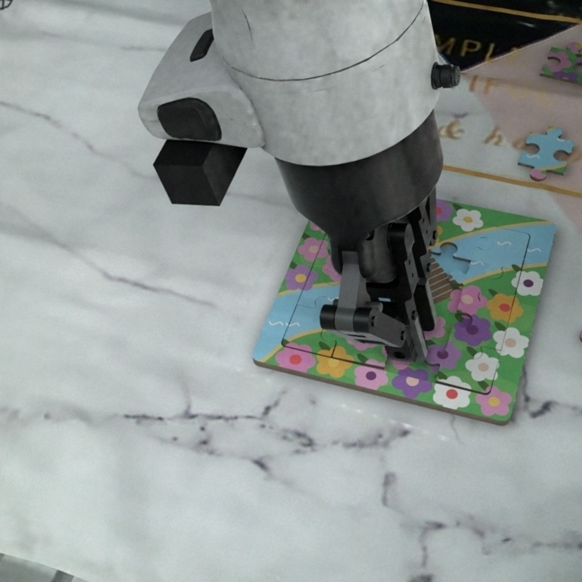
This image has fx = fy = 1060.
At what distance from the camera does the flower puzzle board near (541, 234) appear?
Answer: 64.8 cm
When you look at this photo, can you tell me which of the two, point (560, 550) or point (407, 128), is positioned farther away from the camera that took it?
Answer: point (560, 550)
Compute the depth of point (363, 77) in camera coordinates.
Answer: 41.0 cm
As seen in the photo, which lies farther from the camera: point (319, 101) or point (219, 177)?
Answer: point (219, 177)
